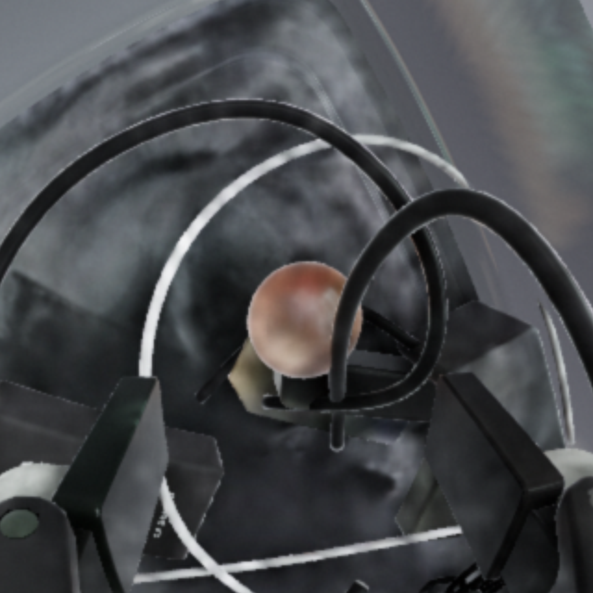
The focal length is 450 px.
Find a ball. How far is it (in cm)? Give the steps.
Position in the image: (278, 323)
Endpoints: (283, 374), (303, 261)
Apparent size = sqrt((303 - 283)^2 + (374 - 261)^2) = 115 px
Actual size: about 3.1 cm
Distance = focal length * actual size / apparent size = 450 * 3.1 / 115 = 12.1 cm
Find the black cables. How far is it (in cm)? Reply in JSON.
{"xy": [473, 330], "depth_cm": 14.3}
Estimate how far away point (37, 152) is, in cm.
14.4
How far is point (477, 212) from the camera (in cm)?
6.8
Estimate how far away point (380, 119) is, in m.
0.158
